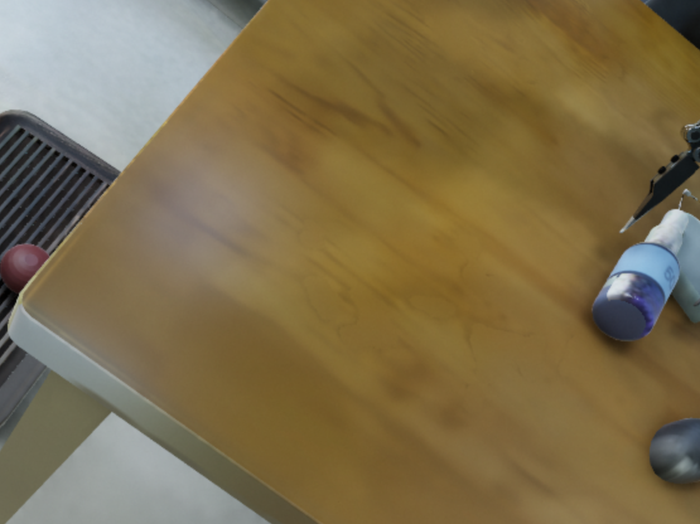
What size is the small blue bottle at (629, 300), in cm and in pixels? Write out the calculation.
True size ≈ 7.2 cm
Endpoints: (611, 337), (660, 243)
Size in pixels = √((660 − 611)² + (337 − 243)²) = 106 px
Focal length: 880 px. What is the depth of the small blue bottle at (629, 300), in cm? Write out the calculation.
Distance from the camera = focal length × true size ÷ size in pixels = 880 × 7.2 ÷ 106 = 59.8 cm
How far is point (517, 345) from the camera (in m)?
0.536
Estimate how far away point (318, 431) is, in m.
0.455
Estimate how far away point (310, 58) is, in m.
0.559
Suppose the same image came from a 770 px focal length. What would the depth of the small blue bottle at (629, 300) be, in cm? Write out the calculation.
Distance from the camera = focal length × true size ÷ size in pixels = 770 × 7.2 ÷ 106 = 52.3 cm
